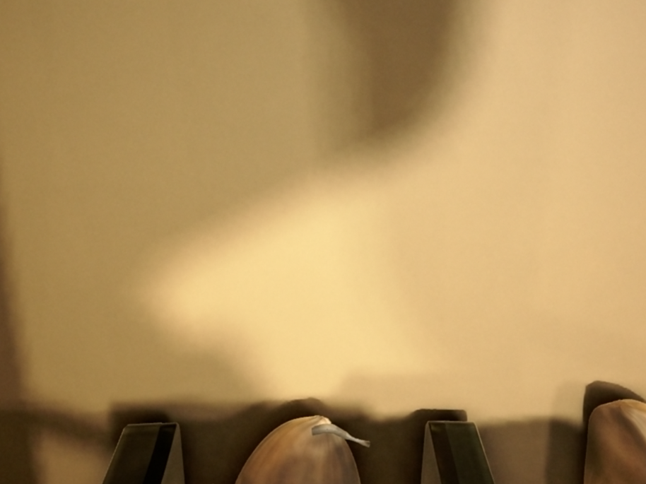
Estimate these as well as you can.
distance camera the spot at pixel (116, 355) 9.8 centimeters
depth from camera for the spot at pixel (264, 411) 10.1 centimeters
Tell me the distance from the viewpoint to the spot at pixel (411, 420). 10.2 centimeters
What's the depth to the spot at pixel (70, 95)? 8.5 centimeters
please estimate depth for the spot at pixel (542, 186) 9.0 centimeters
